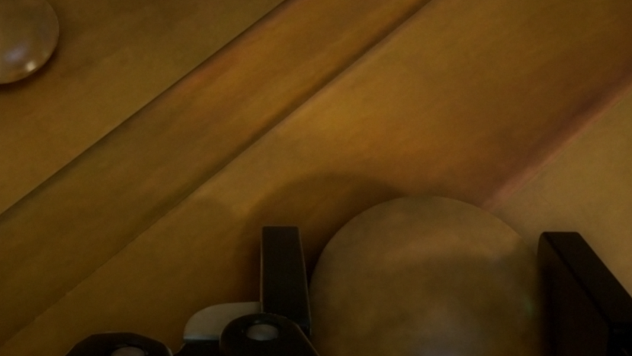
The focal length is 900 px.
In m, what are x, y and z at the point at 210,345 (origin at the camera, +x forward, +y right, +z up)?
(0.131, -0.015, -0.024)

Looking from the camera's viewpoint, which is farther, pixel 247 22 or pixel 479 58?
pixel 247 22

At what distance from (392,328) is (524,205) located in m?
0.050

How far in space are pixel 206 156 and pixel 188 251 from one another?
2.2 cm

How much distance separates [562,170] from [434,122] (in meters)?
0.028

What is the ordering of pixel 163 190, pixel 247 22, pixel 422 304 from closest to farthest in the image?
pixel 422 304
pixel 163 190
pixel 247 22

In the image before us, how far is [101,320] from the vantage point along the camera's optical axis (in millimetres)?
173

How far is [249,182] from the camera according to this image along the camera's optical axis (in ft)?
0.609

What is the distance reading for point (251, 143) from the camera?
0.191m

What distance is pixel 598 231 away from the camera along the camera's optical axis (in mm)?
187

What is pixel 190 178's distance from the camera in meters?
0.188

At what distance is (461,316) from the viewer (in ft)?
0.506

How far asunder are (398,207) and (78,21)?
25.4 cm

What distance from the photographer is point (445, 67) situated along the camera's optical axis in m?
0.199

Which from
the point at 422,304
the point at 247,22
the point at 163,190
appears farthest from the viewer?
the point at 247,22

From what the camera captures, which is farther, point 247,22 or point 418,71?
point 247,22

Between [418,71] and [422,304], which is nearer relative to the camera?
[422,304]

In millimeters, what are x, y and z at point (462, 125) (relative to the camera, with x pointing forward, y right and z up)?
(194, 31, 11)

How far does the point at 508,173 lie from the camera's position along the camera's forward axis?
0.625 ft

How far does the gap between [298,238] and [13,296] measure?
0.061 m

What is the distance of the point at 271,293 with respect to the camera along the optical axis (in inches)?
5.52

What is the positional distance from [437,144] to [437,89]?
0.013 meters

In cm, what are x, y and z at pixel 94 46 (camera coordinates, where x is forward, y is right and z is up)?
(37.6, -9.4, 5.5)
